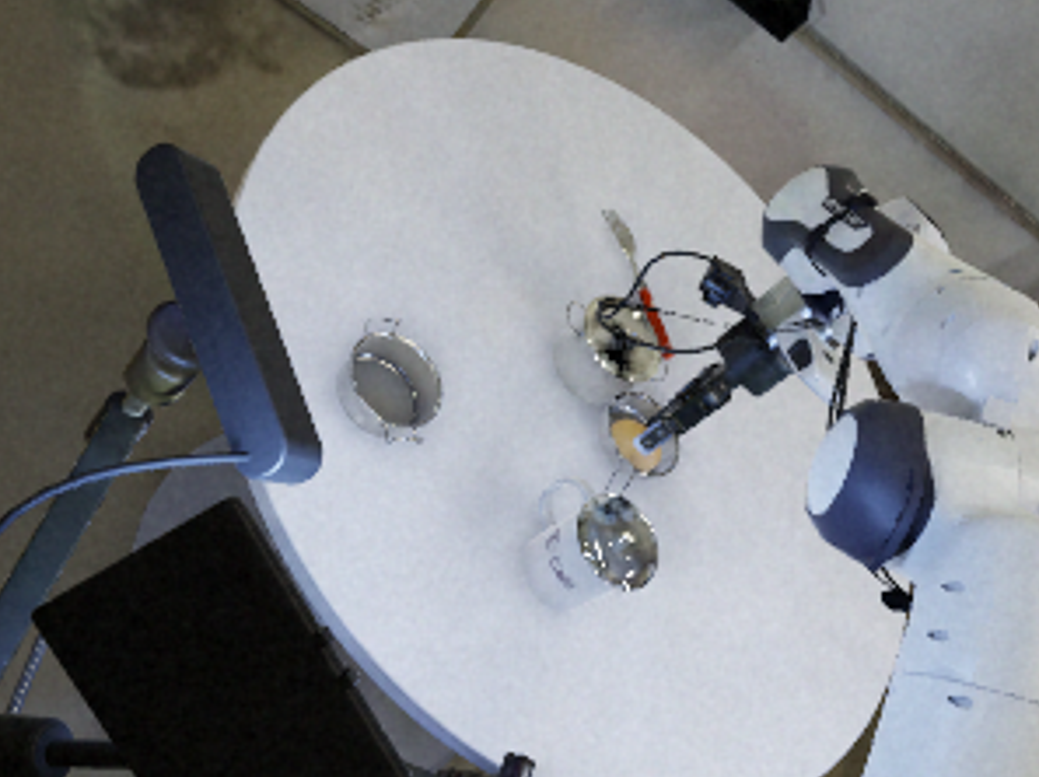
**Question:** How much jaw opening does the low steel pot @ <393, 383> require?
A. 0.3 feet
B. 0.6 feet
**Answer:** A

